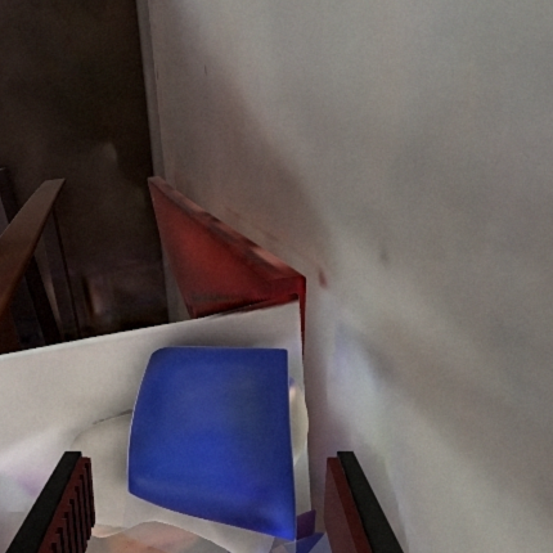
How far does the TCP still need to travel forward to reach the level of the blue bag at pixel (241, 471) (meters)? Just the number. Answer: 0.006
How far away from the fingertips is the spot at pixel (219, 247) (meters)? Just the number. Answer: 0.149
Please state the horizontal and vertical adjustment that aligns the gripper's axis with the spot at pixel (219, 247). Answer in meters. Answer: right: 0.001, up: 0.031
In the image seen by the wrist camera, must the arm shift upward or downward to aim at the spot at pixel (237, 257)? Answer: up
